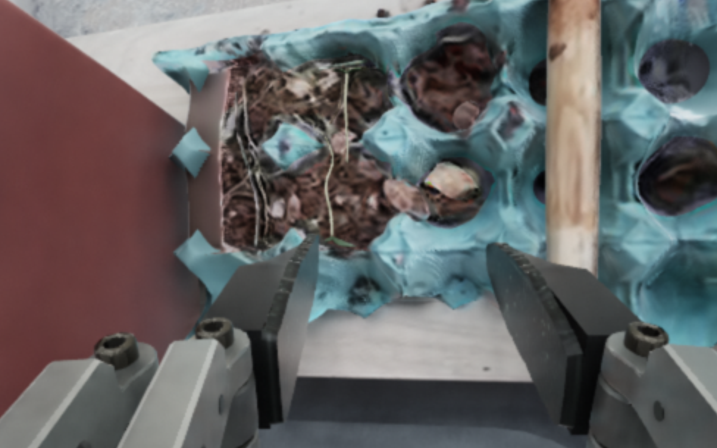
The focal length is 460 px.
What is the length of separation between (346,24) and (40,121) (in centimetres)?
12.6

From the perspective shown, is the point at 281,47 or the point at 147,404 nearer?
the point at 147,404

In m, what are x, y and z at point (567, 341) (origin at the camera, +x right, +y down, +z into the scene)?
(0.035, 0.020, 0.077)

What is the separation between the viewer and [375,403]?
0.543 metres

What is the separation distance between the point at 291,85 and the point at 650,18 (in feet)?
0.502

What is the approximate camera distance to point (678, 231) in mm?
192

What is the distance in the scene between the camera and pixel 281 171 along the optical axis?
0.701 feet

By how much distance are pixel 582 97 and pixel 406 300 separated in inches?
5.05

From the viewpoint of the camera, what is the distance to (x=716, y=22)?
18.8 cm

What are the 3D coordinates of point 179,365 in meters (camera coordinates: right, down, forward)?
(-0.021, 0.016, 0.053)

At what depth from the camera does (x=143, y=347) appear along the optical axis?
6.9 cm

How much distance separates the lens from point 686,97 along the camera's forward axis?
0.660 ft

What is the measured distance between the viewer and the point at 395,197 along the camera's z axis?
211mm

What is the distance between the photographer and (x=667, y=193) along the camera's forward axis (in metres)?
0.201

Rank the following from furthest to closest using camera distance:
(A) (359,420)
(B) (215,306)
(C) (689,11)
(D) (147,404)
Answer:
(A) (359,420)
(C) (689,11)
(B) (215,306)
(D) (147,404)

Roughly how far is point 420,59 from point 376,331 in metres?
0.141

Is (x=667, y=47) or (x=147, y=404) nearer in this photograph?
(x=147, y=404)

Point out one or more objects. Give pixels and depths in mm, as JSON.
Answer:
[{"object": "wooden stick", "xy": [564, 119], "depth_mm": 177}]
